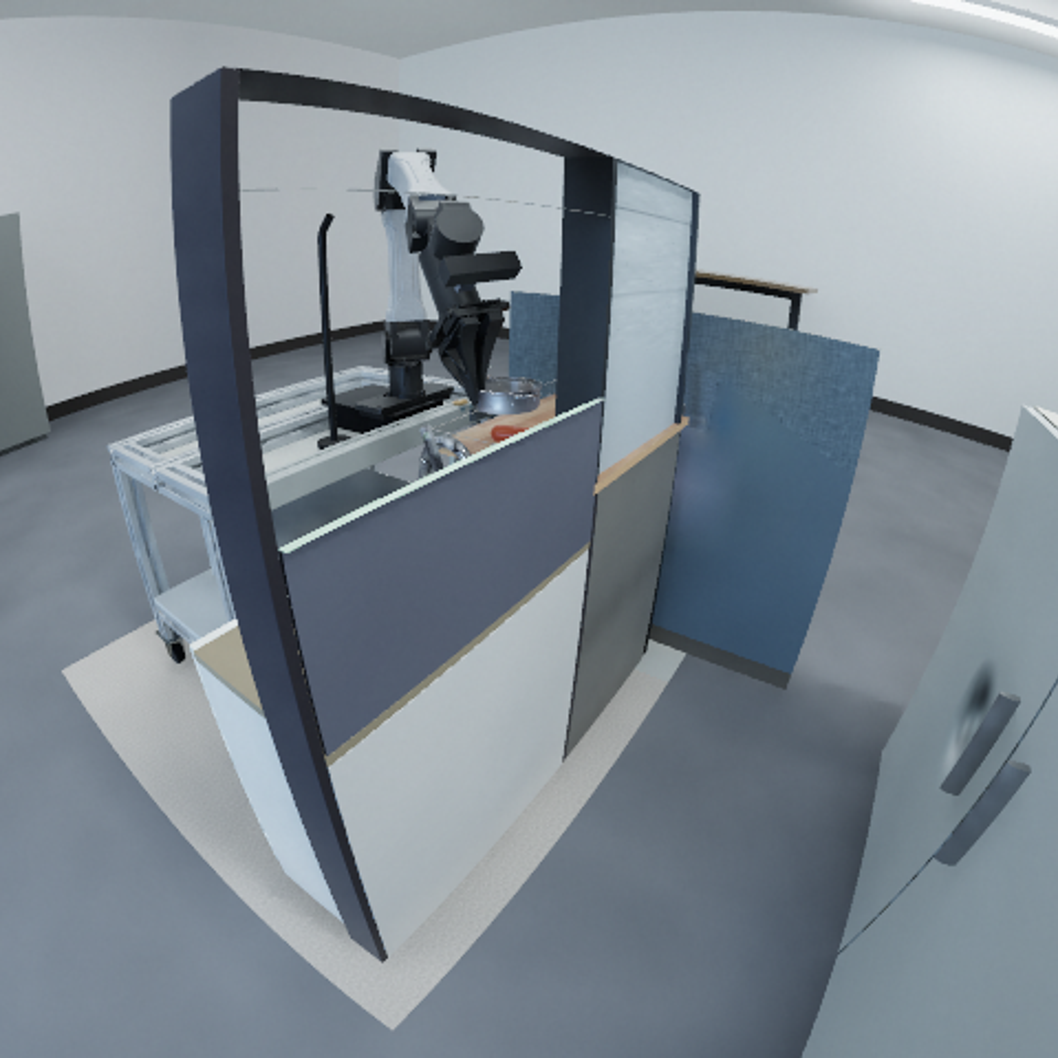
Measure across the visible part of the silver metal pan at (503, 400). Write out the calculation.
True span ≈ 7.8 cm
Edges: (478, 395), (540, 395)
Span in pixels = 540 - 478 = 62 px
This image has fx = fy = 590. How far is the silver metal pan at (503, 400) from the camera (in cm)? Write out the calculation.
Depth = focal length × true span / span in pixels = 590 × 7.8 / 62 = 74.2 cm
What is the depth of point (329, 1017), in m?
0.548
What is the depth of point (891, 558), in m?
1.570
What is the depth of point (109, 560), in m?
1.517
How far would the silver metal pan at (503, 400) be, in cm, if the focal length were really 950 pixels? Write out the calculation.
Depth = focal length × true span / span in pixels = 950 × 7.8 / 62 = 119.5 cm
